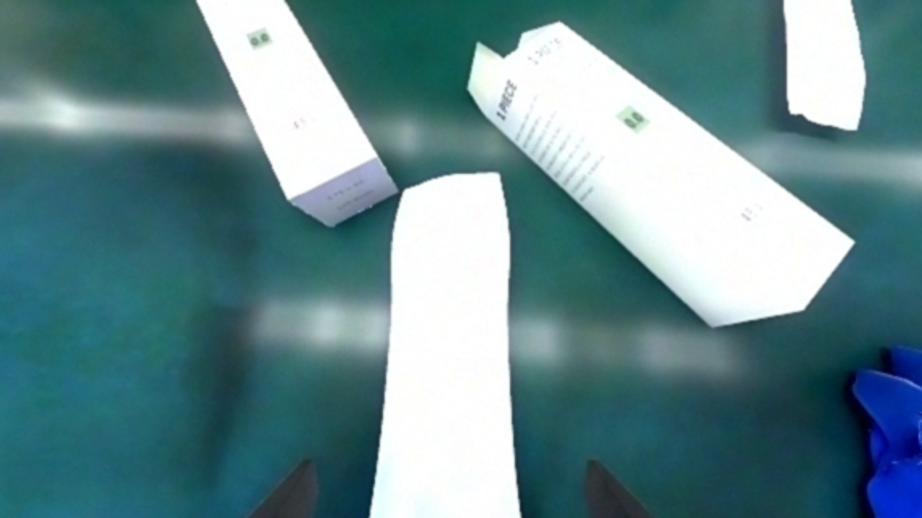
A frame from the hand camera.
**Question:** so is the white carton at (665,182) left of the tool tip or what
Write 1 for yes and 0 for no.
**Answer:** 0

**Question:** so is the spot at (848,295) left of the tool tip or what
Write 1 for yes and 0 for no.
**Answer:** 0

**Question:** so is the spot at (732,24) left of the tool tip or what
Write 1 for yes and 0 for no.
**Answer:** 0

**Question:** Approach-axis distance from fingertips to the white carton at (665,182), please. (Unit: cm) Round it.
**Answer:** 7 centimeters

**Question:** distance from camera to the spot at (848,295) (cm)? Round it.
**Answer:** 17 centimeters

**Question:** distance camera the spot at (732,24)
(Unit: cm) Round it.
**Answer:** 24 centimeters

**Question:** As viewed from the wrist camera, by how much is the white carton at (665,182) above or below the gripper's line (cm)? Round it.
**Answer:** up: 8 centimeters

